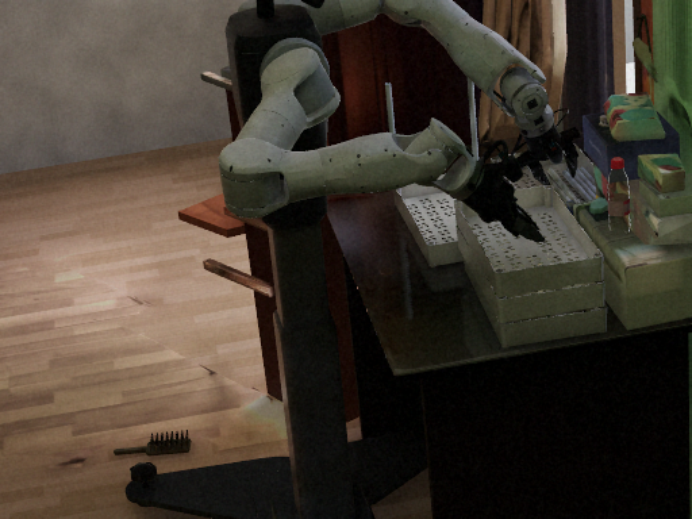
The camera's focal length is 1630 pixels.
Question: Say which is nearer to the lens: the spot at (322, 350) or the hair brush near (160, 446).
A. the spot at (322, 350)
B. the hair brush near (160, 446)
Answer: A. the spot at (322, 350)

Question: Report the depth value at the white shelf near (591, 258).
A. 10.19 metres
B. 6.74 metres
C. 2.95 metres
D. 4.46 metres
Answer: C. 2.95 metres

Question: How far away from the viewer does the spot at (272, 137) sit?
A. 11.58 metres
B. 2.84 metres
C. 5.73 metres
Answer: B. 2.84 metres

